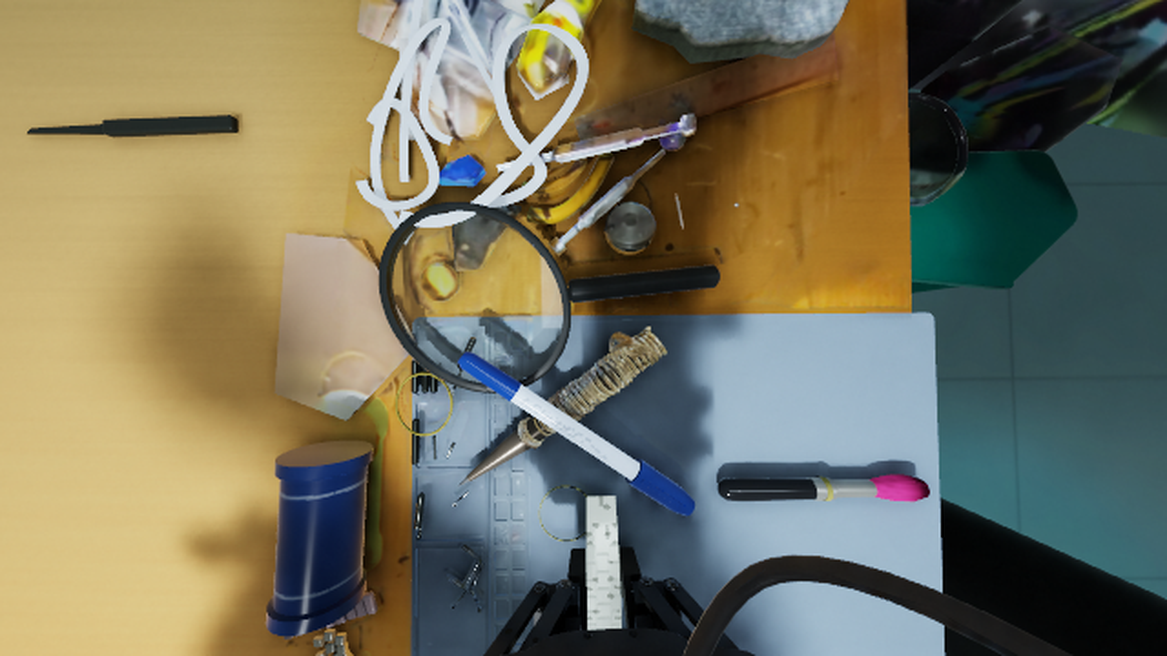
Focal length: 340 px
### Can you estimate how far the blue cylinder at 320,512 is from the black magnifying glass at 447,314? Measure in centimetres. Leave out the unit.
10.3

### How wide must the gripper open to fit around the grey metal cylinder at 633,217? Measure in centimetres. Leave out the unit.
2.7

### At what distance from the camera does the blue cylinder at 320,512 appear? Measure in centimetres. Leave out the unit.
15.1

